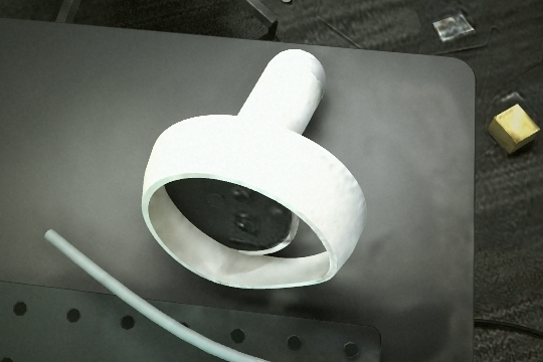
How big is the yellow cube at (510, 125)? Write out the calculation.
Actual size ≈ 6.8 cm
Edges: (500, 113), (526, 143)
Apparent size = √((526 - 500)² + (143 - 113)²) = 40 px
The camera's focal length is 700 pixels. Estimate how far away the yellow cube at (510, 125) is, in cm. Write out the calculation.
Depth = focal length · actual size / apparent size = 700 · 6.8 / 40 = 119.0 cm
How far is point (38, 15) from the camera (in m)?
1.32
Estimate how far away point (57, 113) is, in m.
0.38
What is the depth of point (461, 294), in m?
0.33
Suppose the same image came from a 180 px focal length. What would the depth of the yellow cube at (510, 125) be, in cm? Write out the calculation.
Depth = focal length · actual size / apparent size = 180 · 6.8 / 40 = 30.6 cm
